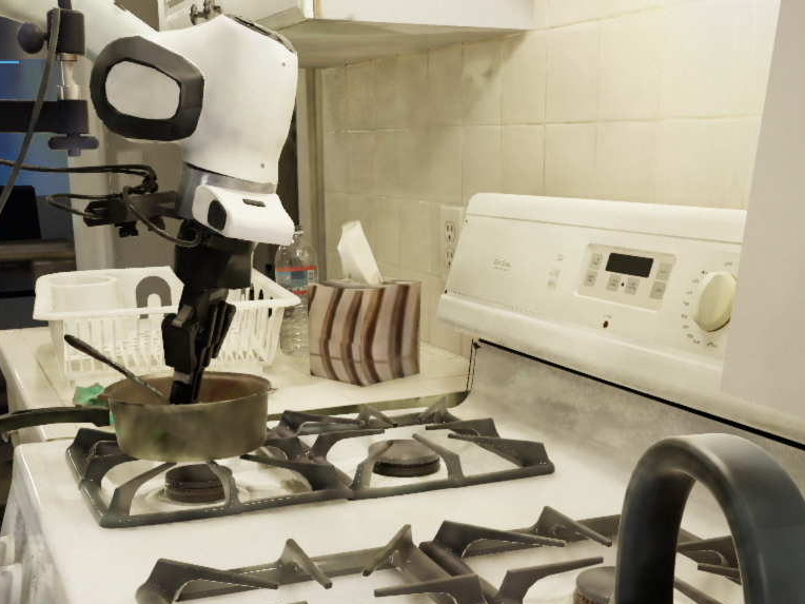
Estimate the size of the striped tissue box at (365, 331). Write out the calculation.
True size: about 15.3 cm
Edges: (308, 333), (420, 330)
Size in the image = sqrt((420 - 308)^2 + (333 - 330)^2) = 112 px
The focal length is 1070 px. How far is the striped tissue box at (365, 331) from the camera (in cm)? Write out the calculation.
Depth = focal length * true size / size in the image = 1070 * 15.3 / 112 = 146.2 cm
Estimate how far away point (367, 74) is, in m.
1.807
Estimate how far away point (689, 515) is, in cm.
97.0
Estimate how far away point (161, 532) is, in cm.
92.0
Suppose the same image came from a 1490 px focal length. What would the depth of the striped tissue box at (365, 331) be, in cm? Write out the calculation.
Depth = focal length * true size / size in the image = 1490 * 15.3 / 112 = 203.5 cm
